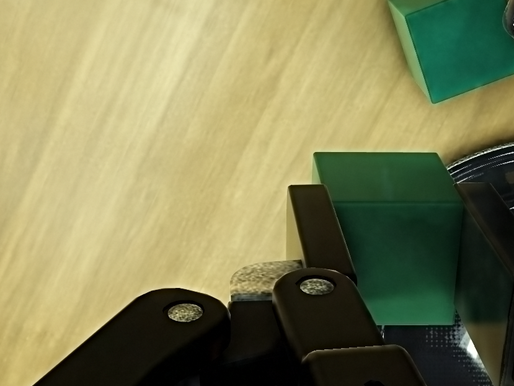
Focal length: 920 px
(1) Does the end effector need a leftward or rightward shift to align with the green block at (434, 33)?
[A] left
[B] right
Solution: B
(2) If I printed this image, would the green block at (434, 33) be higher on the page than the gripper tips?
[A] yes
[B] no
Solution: A
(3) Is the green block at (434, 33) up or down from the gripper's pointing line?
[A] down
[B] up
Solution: B
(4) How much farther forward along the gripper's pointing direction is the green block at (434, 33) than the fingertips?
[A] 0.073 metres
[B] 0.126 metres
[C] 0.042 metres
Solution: A
